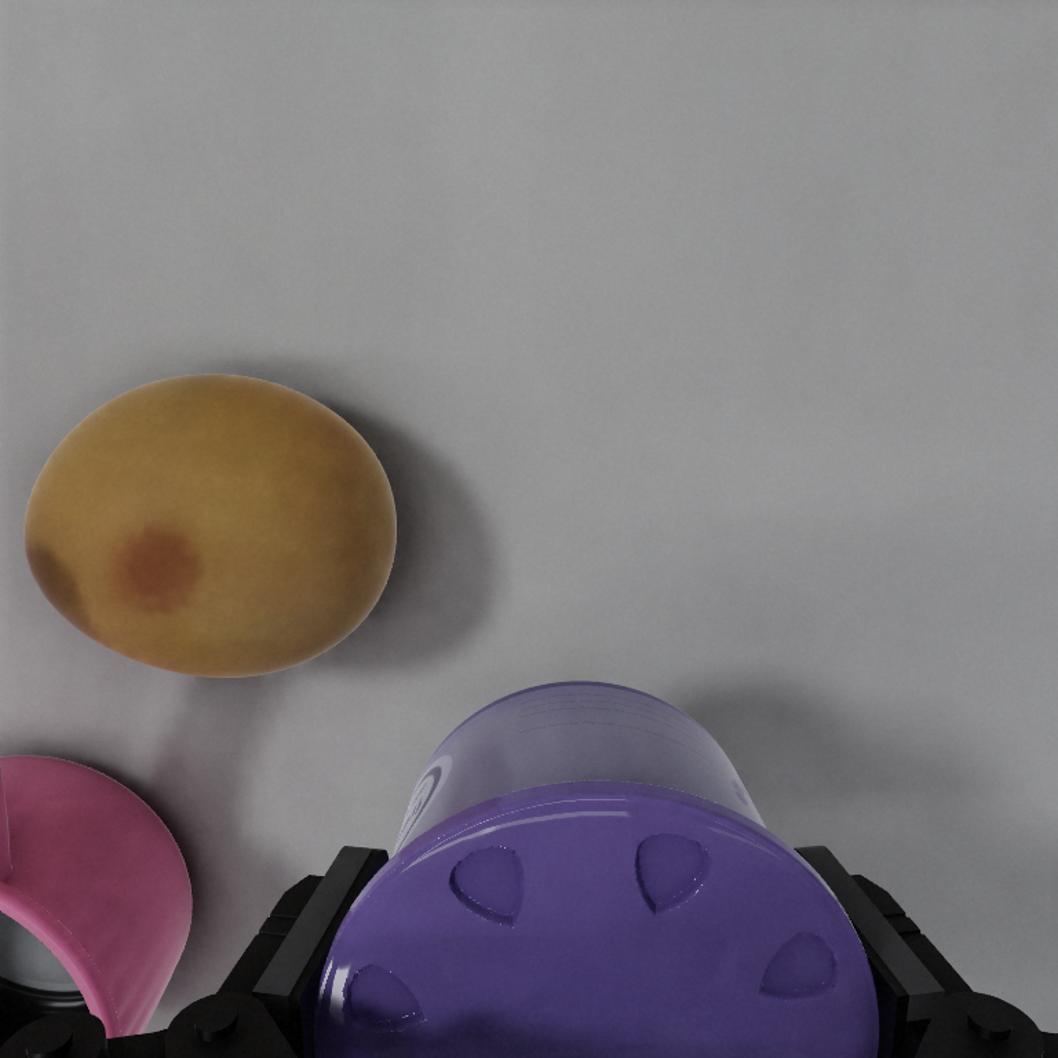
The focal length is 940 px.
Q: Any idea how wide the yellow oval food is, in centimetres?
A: 7.0
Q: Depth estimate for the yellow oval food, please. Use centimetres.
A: 17.3
